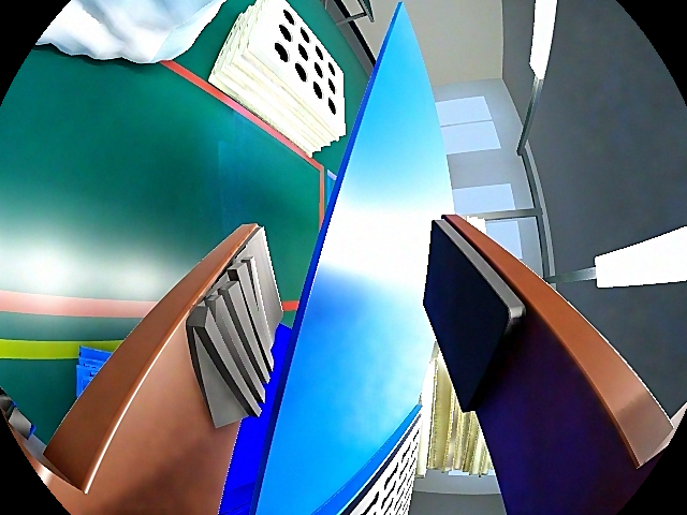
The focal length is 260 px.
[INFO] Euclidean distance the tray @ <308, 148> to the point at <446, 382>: 66.2 centimeters
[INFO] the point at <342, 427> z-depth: 9.3 centimeters
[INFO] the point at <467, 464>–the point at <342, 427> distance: 64.3 centimeters
